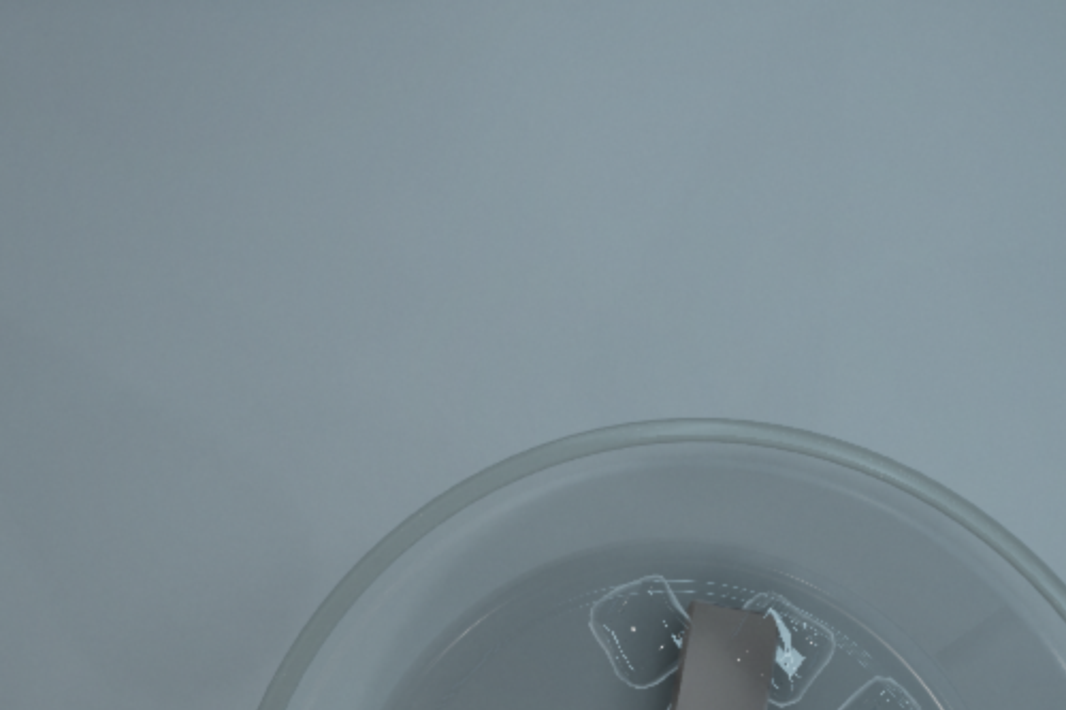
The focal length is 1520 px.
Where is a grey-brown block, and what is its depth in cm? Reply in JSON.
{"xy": [704, 666], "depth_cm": 30.4}
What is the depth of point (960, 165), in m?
0.35
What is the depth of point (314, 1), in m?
0.36
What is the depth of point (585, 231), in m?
0.34
